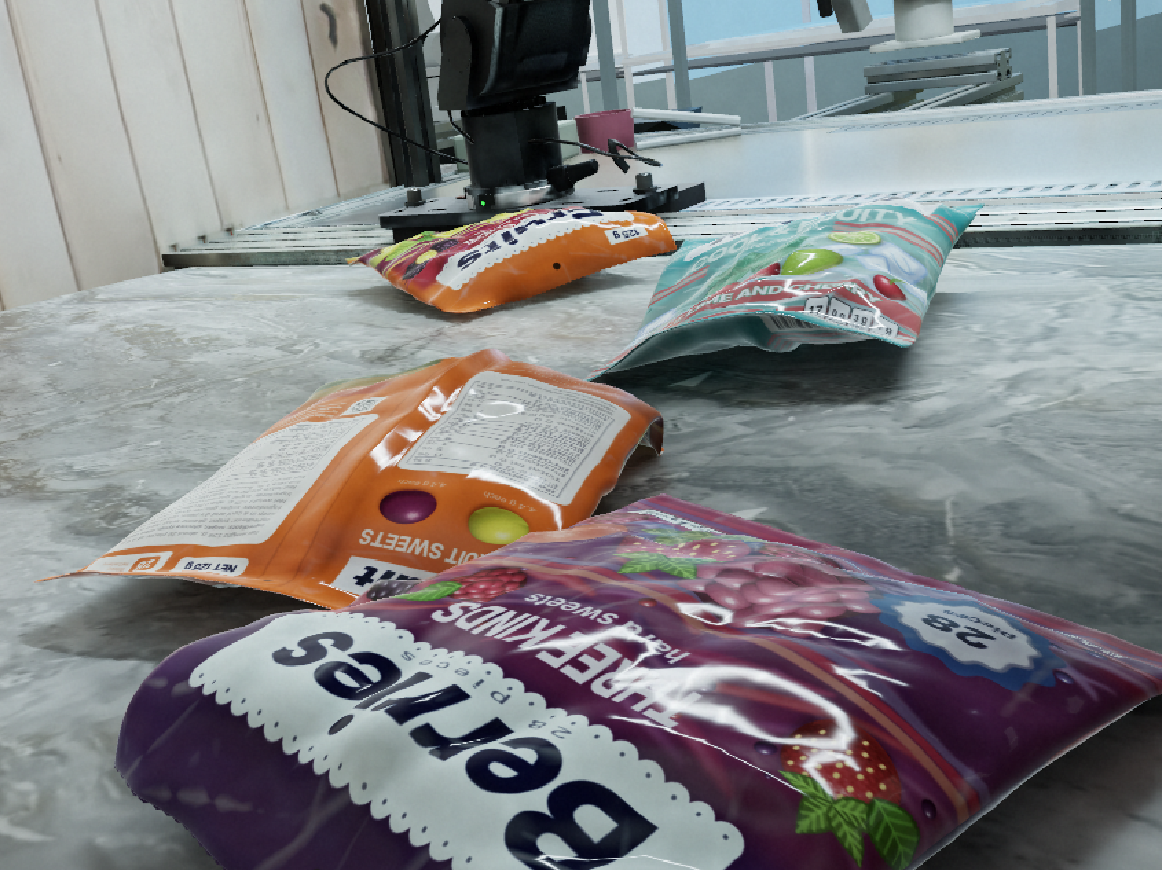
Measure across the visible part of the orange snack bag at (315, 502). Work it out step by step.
Real span ≈ 14.7 cm
Endpoints: (107, 577), (626, 391)
Apparent span = √((626 − 107)² + (577 − 391)²) = 551 px
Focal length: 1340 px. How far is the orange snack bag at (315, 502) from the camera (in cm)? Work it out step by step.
Distance from the camera = focal length × real span ÷ apparent span = 1340 × 14.7 ÷ 551 = 35.7 cm
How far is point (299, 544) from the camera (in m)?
0.320
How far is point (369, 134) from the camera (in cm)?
122.2
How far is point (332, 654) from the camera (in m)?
0.225
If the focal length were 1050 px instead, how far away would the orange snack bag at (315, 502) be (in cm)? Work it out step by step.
Distance from the camera = focal length × real span ÷ apparent span = 1050 × 14.7 ÷ 551 = 28.0 cm
